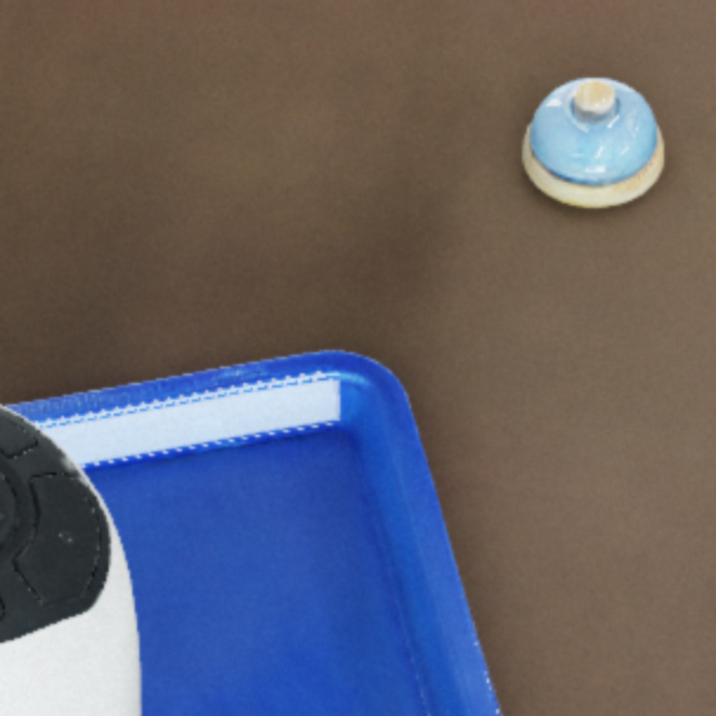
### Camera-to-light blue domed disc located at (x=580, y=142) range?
Along the camera's viewing axis, the light blue domed disc located at (x=580, y=142) is 1.84 m out.

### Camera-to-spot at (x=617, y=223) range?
Along the camera's viewing axis, the spot at (x=617, y=223) is 1.85 m out.

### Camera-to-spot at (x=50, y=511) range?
Along the camera's viewing axis, the spot at (x=50, y=511) is 0.85 m out.

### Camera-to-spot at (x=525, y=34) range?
Along the camera's viewing axis, the spot at (x=525, y=34) is 1.93 m out.

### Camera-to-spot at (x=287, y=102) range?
Along the camera's viewing axis, the spot at (x=287, y=102) is 1.91 m out.

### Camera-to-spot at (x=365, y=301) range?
Along the camera's viewing axis, the spot at (x=365, y=301) is 1.82 m out.

